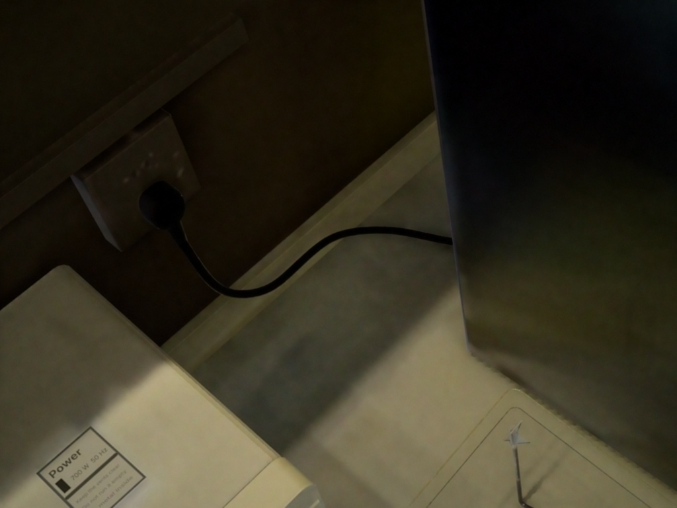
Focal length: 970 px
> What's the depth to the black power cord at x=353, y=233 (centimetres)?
~99.2 cm.
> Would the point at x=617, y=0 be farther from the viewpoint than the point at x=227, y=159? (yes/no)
No.
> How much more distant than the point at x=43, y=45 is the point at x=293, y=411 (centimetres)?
~24.5 cm.
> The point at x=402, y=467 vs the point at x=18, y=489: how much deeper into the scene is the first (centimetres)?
~24.2 cm.
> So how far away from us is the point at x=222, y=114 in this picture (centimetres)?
~85.4 cm.
